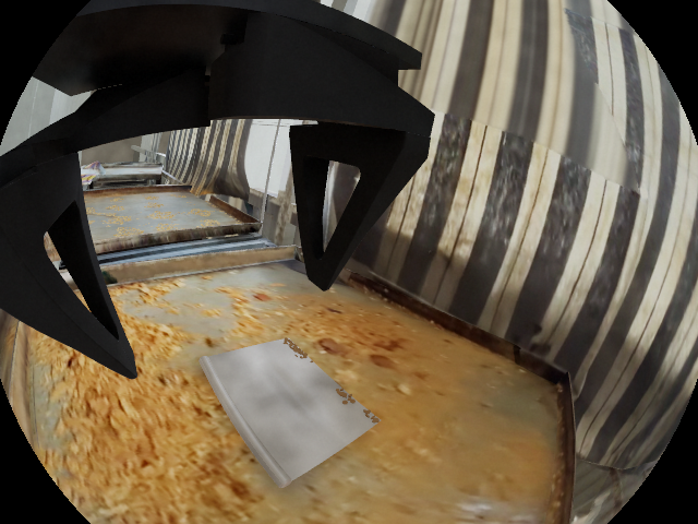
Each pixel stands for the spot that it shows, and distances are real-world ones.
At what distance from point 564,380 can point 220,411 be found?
1.151ft

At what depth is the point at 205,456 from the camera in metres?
0.10

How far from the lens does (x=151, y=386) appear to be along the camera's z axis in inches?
4.96

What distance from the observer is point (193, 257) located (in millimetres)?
294

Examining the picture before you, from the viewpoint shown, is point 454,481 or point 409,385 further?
point 409,385

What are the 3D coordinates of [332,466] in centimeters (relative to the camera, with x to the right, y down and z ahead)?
(-1.0, 12.3, 11.7)

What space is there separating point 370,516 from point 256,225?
52.1 centimetres

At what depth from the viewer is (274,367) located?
0.603ft

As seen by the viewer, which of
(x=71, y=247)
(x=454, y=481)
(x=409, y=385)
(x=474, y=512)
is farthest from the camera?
(x=409, y=385)

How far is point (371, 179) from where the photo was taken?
0.270 ft

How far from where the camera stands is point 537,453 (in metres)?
0.12

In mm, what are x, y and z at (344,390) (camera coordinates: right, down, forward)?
(-4, 101, 182)

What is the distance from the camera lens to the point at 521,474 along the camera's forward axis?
109mm

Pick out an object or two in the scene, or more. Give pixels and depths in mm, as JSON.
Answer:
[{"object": "grey scraper", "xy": [281, 392], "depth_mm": 161}, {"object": "metal baking tray", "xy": [107, 223], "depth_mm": 351}]

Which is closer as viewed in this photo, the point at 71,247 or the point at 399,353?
the point at 71,247

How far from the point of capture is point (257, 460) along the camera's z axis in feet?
0.35

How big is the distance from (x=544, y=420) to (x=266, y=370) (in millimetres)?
266

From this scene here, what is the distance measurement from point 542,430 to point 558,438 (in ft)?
0.07
